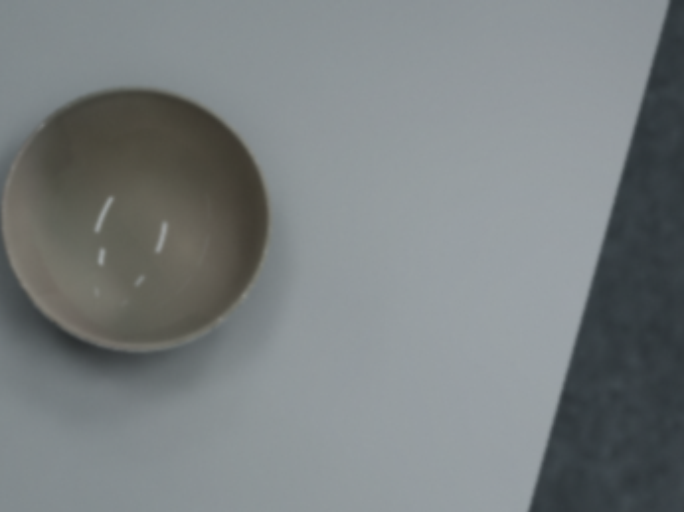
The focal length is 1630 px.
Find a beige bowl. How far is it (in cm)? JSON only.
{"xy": [101, 232], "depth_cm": 97.4}
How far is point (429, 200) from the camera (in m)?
1.008
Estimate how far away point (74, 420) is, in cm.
96.3
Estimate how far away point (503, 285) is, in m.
1.007
